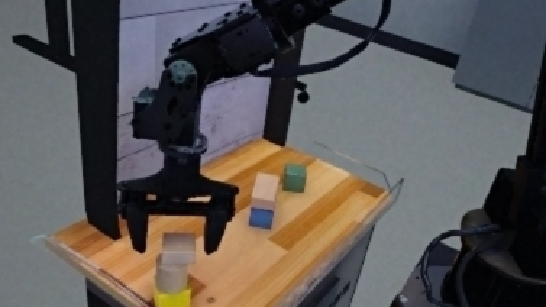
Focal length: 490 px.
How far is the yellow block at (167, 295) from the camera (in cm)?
44.9
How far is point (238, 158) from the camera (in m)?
0.752
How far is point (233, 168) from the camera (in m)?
0.725
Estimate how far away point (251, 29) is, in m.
0.319
